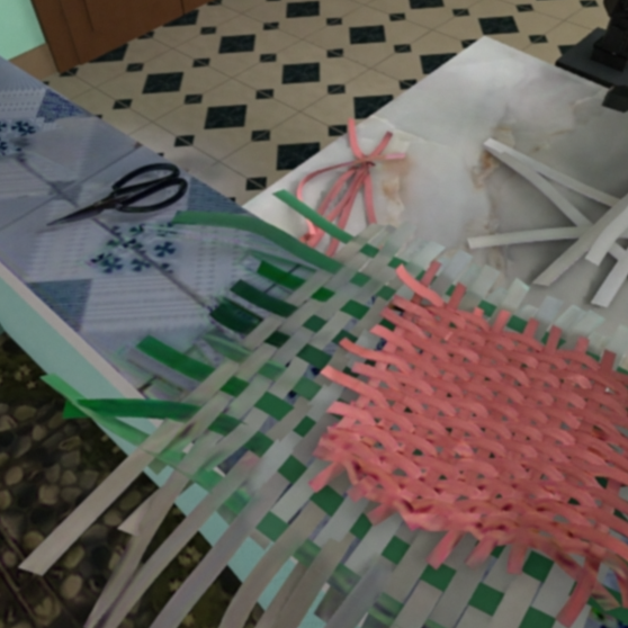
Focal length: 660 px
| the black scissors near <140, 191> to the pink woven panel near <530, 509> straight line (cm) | 53.7 |
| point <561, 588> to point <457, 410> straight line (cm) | 15.6 |
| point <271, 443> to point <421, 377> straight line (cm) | 14.4 |
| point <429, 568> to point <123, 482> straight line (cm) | 25.4 |
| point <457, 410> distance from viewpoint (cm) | 57.0 |
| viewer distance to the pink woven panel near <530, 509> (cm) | 50.2 |
